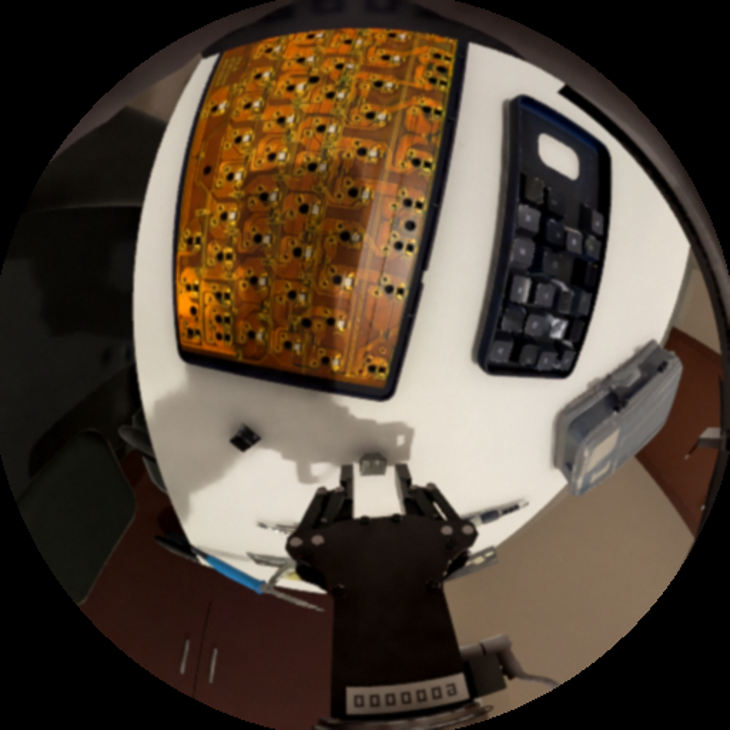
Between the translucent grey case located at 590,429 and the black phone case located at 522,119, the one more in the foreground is the black phone case.
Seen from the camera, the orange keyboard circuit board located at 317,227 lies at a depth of nine centimetres.
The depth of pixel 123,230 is forty-nine centimetres.
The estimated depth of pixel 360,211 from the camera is nine centimetres.
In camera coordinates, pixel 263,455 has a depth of eighteen centimetres.
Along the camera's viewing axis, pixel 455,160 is nine centimetres out.
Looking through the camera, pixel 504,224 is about ten centimetres away.
